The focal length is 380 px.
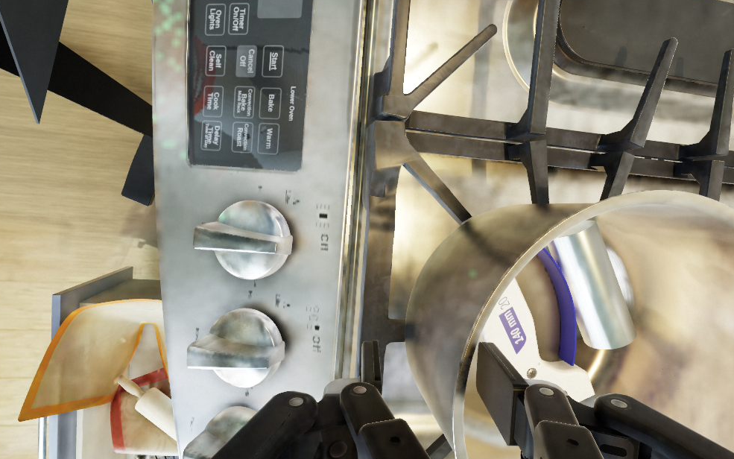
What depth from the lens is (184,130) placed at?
10.26 inches

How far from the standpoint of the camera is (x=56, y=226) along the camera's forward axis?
1050 mm

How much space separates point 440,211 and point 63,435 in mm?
903

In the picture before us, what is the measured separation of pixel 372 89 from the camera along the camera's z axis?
24.5 cm

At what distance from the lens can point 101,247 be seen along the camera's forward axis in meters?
1.073

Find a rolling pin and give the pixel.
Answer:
(157, 404)

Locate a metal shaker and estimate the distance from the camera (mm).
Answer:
(598,306), 231 mm

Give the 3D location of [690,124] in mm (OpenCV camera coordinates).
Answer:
(310, -101, 359)

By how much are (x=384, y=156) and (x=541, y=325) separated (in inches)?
6.08

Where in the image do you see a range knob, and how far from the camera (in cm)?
[260, 250], 22.2 cm

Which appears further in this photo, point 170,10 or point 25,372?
point 25,372

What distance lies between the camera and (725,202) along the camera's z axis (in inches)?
14.69

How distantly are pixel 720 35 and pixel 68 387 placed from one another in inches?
43.21

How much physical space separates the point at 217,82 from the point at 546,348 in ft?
0.946

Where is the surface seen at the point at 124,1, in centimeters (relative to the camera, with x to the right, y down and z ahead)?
(-65.6, -62.0, 103.6)

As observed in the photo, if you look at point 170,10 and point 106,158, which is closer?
point 170,10

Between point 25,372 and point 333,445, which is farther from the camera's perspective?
point 25,372

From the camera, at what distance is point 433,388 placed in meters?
0.179

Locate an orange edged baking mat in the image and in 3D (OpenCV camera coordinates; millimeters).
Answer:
[90,370], at (-586, 299, 806)

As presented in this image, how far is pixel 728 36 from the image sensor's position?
32.1 cm

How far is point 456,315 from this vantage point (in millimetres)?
164
